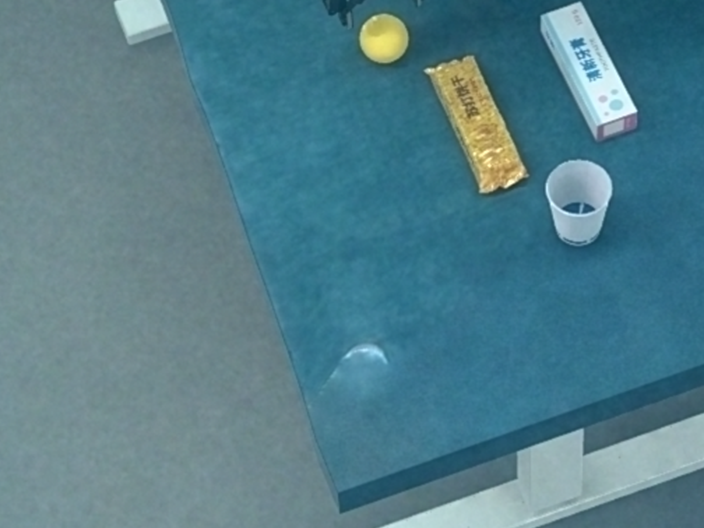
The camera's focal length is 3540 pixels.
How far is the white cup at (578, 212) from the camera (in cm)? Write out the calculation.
True size ≈ 11.0 cm
Opposite edges: (578, 160), (578, 245)
Size in the image = 245 - 160 = 85 px
Distance = focal length × true size / size in the image = 3540 × 11.0 / 85 = 458.1 cm
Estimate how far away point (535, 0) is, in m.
4.619
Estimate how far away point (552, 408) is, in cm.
432.8
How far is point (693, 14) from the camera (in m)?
4.602
